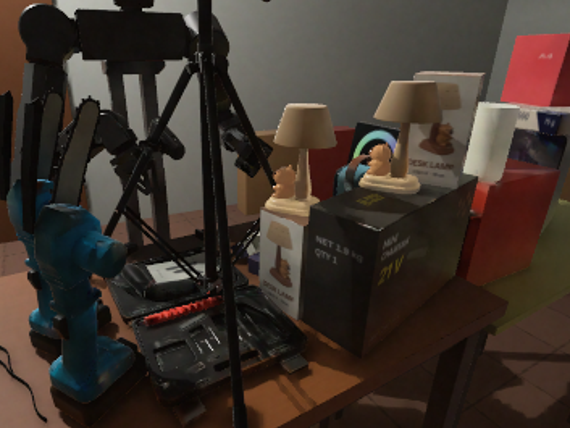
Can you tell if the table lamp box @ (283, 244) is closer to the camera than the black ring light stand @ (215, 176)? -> No
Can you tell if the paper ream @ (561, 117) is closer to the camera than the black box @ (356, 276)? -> No
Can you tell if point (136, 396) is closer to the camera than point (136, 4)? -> Yes
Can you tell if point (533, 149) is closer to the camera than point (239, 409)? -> No
